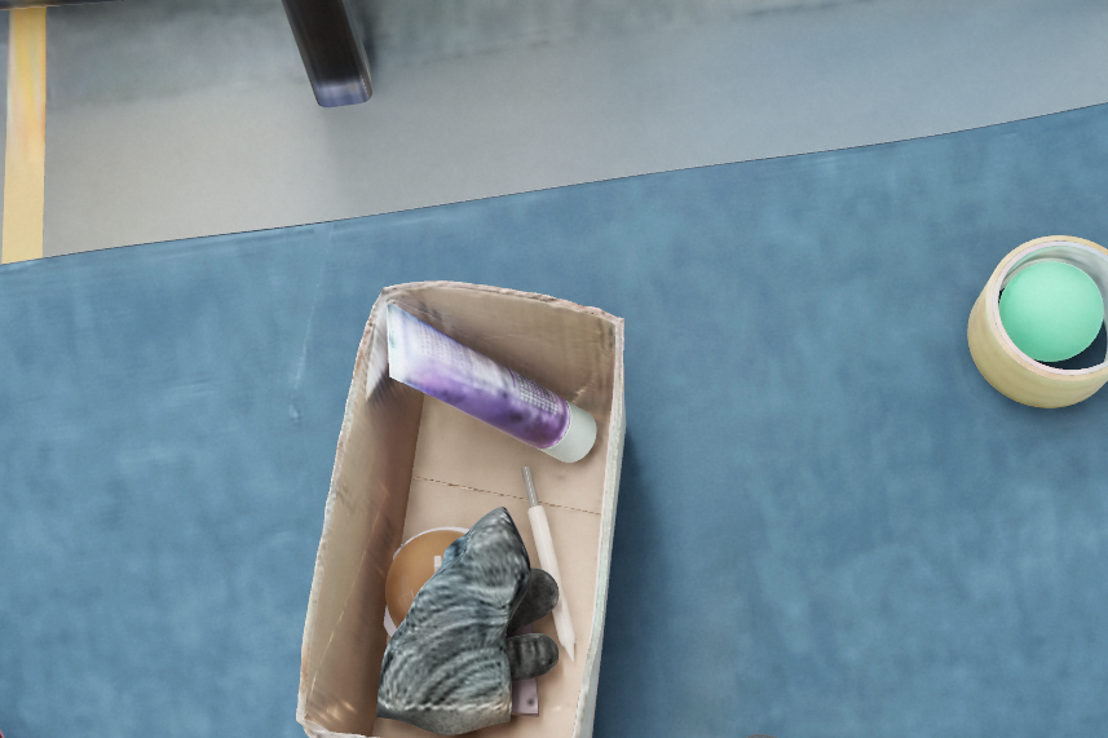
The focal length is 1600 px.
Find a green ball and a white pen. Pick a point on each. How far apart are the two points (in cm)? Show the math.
Green ball: at (1062, 323), depth ≈ 91.6 cm
White pen: at (534, 512), depth ≈ 93.4 cm
Offset across the image ≈ 32.1 cm
Depth offset = 93.4 - 91.6 = 1.8 cm
Distance = √(offset across the image² + depth offset²) = √(32.1² + 1.8²) = 32.2 cm
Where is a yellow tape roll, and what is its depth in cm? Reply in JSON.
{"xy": [1000, 371], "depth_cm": 93.8}
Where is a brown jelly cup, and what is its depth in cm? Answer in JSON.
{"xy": [416, 566], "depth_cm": 87.0}
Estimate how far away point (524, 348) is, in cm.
87.8
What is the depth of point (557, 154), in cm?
184.4
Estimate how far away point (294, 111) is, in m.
1.877
